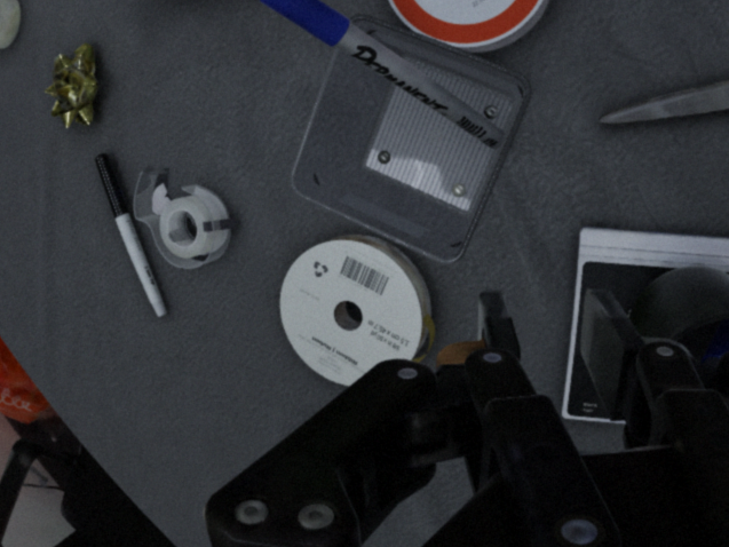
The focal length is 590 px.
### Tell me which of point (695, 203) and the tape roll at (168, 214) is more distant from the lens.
The tape roll at (168, 214) is deeper.

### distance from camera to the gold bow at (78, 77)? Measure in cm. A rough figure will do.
Depth: 41cm.

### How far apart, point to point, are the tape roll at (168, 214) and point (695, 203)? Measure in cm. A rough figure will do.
I'd say 35cm.

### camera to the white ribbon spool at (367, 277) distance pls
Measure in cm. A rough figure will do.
Looks like 37cm.

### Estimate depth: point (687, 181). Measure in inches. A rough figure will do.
Roughly 12in.

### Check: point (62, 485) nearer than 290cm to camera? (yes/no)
yes

